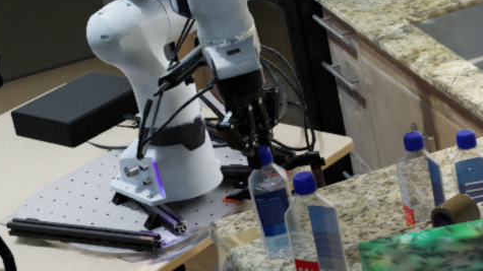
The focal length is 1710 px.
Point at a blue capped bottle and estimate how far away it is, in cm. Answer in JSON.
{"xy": [309, 220], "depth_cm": 229.1}
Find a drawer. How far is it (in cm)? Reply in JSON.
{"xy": [350, 87], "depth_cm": 392.9}
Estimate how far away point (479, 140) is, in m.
3.05
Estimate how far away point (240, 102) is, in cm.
260.0
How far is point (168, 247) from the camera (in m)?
3.03
